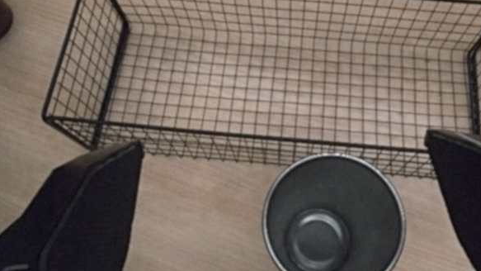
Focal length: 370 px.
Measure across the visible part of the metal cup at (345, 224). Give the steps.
True size ≈ 8.4 cm
Endpoints: (262, 224), (405, 224)
Apparent size = 405 - 262 = 143 px
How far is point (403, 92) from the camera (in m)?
0.374
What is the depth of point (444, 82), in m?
0.375
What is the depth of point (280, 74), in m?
0.378
